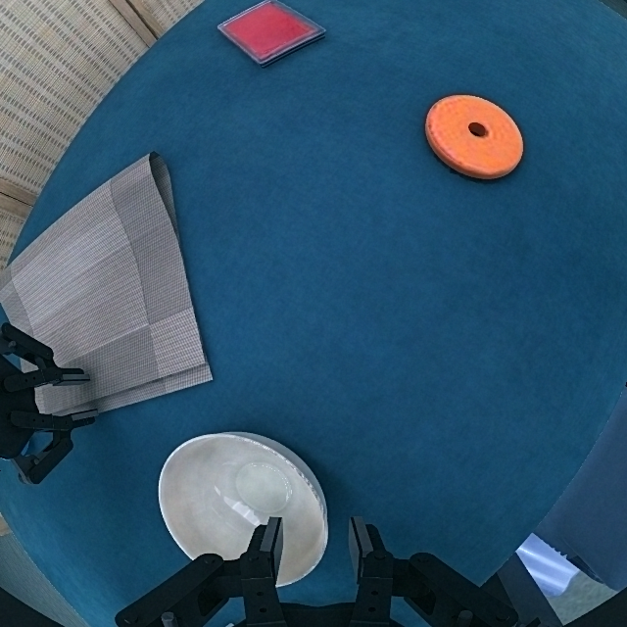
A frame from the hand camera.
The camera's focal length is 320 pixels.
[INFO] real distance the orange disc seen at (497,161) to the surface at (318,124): 0.16m
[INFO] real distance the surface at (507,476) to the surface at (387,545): 0.11m
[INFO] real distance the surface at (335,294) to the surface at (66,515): 0.43m
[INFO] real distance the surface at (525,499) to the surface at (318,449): 0.18m
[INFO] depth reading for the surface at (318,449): 0.22m
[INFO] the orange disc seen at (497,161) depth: 0.21m
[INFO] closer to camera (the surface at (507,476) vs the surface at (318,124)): The surface at (507,476)
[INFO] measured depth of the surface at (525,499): 0.19m
